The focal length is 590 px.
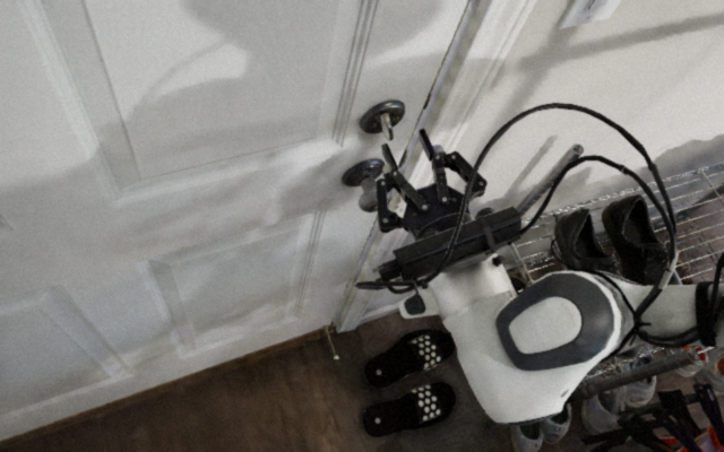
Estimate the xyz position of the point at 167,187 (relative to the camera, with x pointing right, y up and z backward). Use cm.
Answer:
(-23.5, 4.7, -71.4)

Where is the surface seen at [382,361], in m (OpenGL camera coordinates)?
(0.060, -0.387, -1.685)

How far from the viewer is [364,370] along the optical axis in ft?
5.458

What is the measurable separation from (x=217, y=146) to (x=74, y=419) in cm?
116.5

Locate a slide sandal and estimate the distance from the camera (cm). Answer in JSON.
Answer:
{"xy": [414, 413], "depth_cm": 163.7}

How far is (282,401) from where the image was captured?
161.8 centimetres

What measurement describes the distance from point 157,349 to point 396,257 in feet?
2.816

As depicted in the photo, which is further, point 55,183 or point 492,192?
point 492,192

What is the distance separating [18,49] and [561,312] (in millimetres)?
514

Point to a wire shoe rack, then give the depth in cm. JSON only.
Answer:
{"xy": [577, 393], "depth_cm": 119.1}

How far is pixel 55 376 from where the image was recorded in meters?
1.160

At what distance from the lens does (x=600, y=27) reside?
29.64 inches

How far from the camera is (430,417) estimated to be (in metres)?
1.622

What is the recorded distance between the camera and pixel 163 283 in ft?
3.189

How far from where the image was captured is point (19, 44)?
0.449 metres

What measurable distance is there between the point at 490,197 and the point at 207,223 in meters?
0.603

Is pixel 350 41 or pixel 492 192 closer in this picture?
pixel 350 41

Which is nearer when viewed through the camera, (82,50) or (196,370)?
(82,50)

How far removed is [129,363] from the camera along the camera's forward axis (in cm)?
126.8

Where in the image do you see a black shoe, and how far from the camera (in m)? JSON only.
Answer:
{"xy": [585, 246], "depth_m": 1.255}

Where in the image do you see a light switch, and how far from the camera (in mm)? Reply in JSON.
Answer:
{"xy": [583, 12], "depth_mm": 692}
